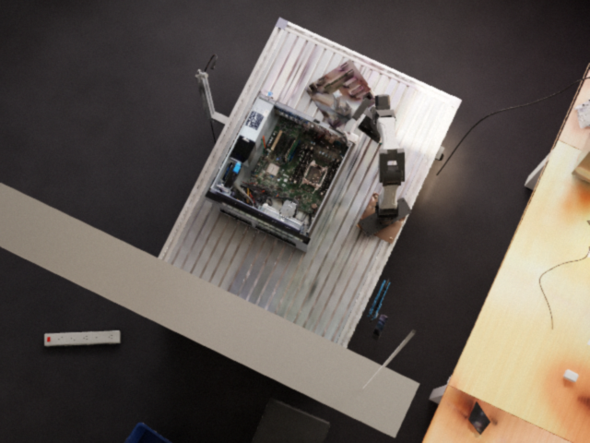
**Question:** Depth reading at the spot at (296, 45) (feet)? Digits only.
**Answer:** 15.5

**Question:** quick q: the power strip at (51, 339) under 40 feet from the cam? Write 1 for yes and 0 for no.
**Answer:** 1

**Question:** Is it the case that the spot at (216, 33) is closer to the camera than the spot at (338, 341)? Write 1 for yes and 0 for no.
**Answer:** 0

**Question:** From where this photo was taken, how far away is the spot at (178, 347) (feet)? Digits only.
**Answer:** 17.5

